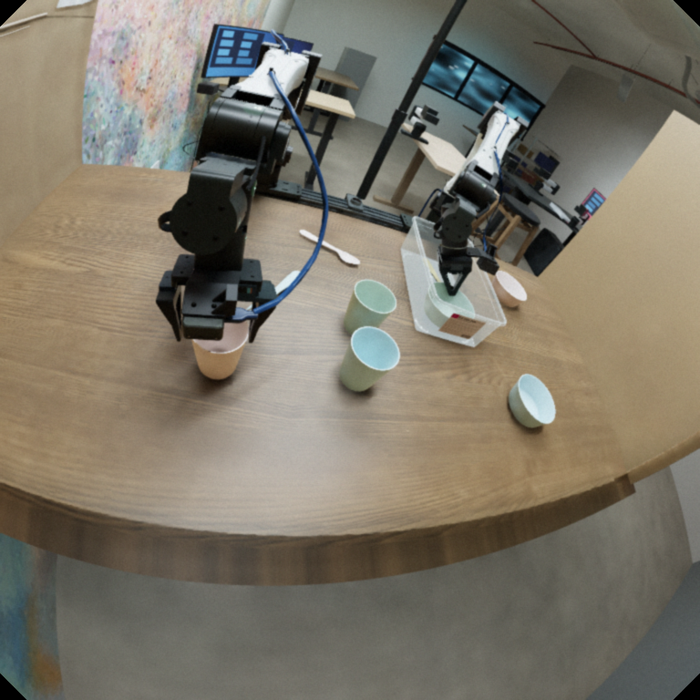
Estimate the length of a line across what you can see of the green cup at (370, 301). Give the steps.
True size ≈ 9.9 cm
Edges: (345, 327), (385, 287)
Size in pixels = √((385 - 345)² + (327 - 287)²) = 57 px
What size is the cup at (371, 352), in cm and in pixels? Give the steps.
True size ≈ 10.0 cm
Edges: (342, 381), (389, 335)
Size in pixels = √((389 - 342)² + (381 - 335)²) = 66 px
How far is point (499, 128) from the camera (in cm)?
53.5
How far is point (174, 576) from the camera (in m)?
0.270
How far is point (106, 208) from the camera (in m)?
0.542
